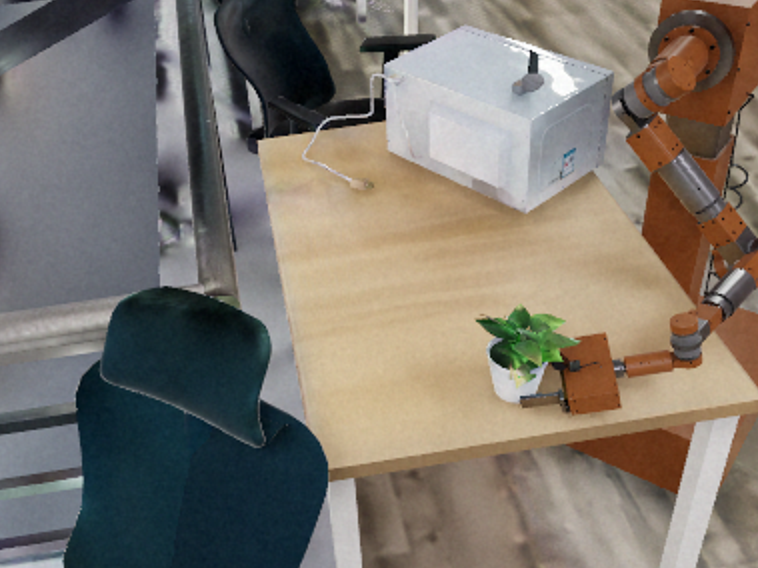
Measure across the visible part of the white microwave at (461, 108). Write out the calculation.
Physical span: about 56.6 cm
Edges: (384, 84), (603, 152)
Span in the image = sqrt((603 - 384)^2 + (152 - 84)^2) = 229 px
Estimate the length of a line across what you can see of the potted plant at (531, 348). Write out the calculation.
Physical span: about 14.7 cm
Edges: (488, 363), (567, 337)
Span in the image = sqrt((567 - 488)^2 + (363 - 337)^2) = 83 px
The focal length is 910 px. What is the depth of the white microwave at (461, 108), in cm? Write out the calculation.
Depth = focal length * physical span / span in the image = 910 * 56.6 / 229 = 224.9 cm
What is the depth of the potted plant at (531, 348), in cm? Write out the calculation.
Depth = focal length * physical span / span in the image = 910 * 14.7 / 83 = 161.2 cm
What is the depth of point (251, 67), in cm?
301.1
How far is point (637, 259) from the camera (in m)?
1.995
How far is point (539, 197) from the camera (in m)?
2.142
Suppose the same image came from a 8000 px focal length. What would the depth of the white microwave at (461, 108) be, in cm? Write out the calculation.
Depth = focal length * physical span / span in the image = 8000 * 56.6 / 229 = 1977.3 cm
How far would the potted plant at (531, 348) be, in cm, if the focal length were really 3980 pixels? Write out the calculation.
Depth = focal length * physical span / span in the image = 3980 * 14.7 / 83 = 704.9 cm
